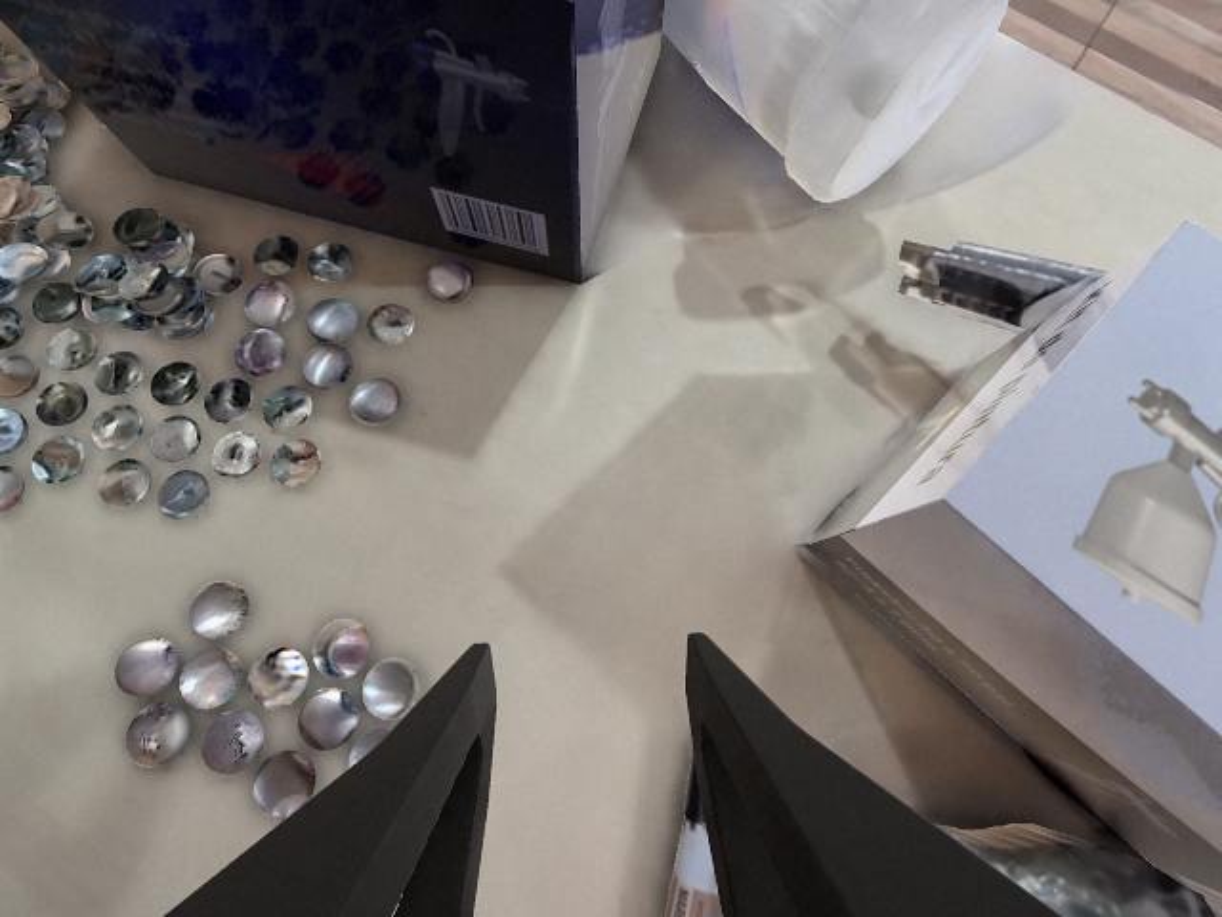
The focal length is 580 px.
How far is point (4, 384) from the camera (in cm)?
24.8
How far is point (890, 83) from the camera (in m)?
0.21
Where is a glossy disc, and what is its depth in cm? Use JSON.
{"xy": [230, 392], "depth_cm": 25.0}
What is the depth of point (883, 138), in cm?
24.5
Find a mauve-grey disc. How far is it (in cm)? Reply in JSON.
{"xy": [283, 791], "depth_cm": 20.7}
